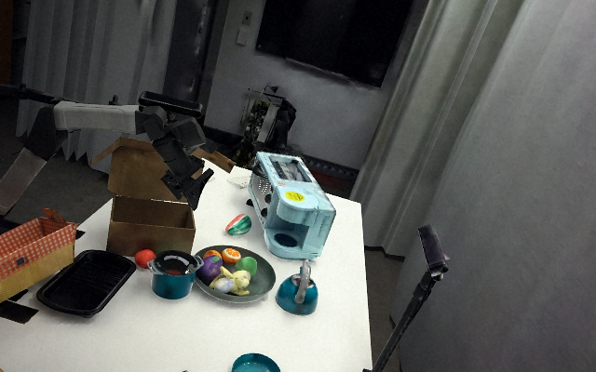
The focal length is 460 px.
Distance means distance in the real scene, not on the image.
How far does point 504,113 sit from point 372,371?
1.370m

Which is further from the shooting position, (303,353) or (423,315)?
(423,315)

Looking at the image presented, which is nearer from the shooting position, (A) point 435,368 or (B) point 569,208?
(B) point 569,208

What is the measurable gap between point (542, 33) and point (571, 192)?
2.670ft

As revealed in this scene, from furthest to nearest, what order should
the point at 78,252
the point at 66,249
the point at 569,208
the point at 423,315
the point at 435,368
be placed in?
1. the point at 423,315
2. the point at 435,368
3. the point at 569,208
4. the point at 78,252
5. the point at 66,249

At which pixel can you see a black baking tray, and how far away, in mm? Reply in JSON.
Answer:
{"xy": [69, 287], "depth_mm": 1137}

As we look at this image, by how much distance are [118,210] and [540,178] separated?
1394 millimetres

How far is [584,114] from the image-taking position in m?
1.443

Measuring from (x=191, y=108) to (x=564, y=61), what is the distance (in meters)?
1.280

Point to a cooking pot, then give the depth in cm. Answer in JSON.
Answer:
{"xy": [177, 285], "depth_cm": 118.0}

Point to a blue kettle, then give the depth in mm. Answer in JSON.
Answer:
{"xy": [306, 301], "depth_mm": 1282}

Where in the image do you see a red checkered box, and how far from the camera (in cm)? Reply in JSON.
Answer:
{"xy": [35, 250], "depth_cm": 104.6}

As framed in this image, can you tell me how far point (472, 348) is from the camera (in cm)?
170.5

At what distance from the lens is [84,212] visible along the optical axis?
283.8 centimetres

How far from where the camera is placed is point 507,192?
1.766 metres

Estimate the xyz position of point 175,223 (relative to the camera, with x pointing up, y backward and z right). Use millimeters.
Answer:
(-121, -1477, -391)

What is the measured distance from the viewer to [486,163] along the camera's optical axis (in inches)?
80.32

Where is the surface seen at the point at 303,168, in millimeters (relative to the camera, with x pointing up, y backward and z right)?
(66, -1763, 20)

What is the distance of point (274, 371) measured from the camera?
3.501ft

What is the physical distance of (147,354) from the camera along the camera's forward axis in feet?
3.353

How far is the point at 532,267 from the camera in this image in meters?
1.478
